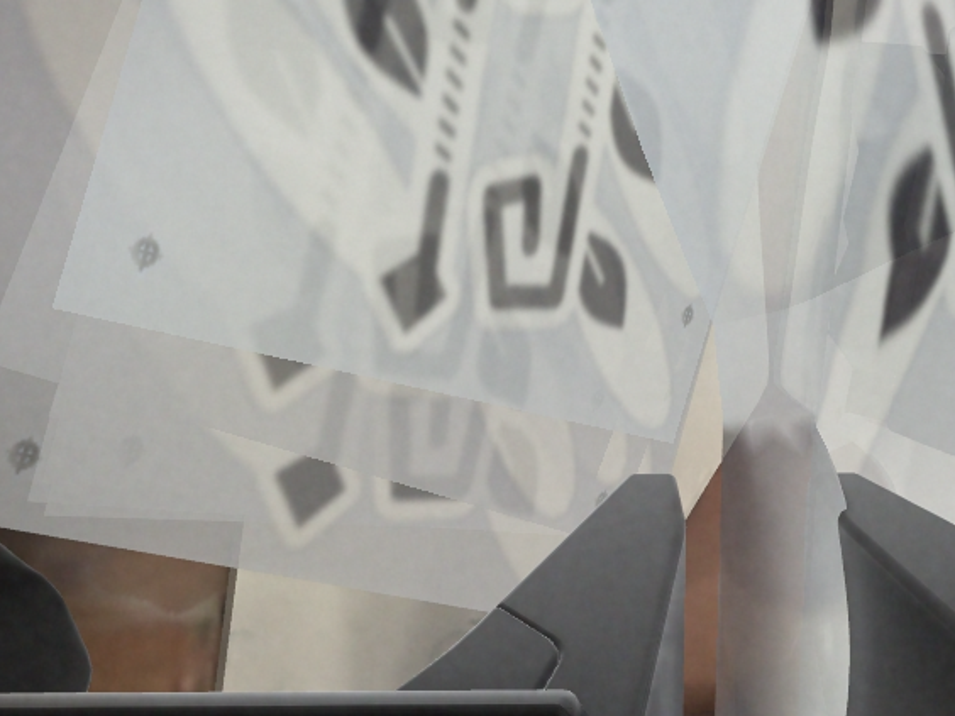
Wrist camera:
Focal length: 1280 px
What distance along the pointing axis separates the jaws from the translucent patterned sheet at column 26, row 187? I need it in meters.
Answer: 0.044 meters
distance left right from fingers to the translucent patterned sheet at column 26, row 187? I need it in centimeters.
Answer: left by 7.8 centimeters
